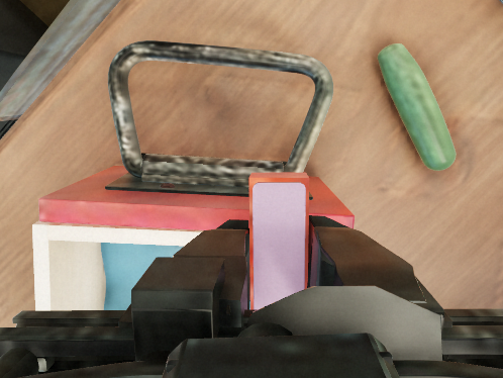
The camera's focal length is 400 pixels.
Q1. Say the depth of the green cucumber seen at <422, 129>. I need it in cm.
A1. 20.9

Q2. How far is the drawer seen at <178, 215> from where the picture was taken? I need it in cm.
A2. 14.3

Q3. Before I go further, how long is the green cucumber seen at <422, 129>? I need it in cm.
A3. 7.2

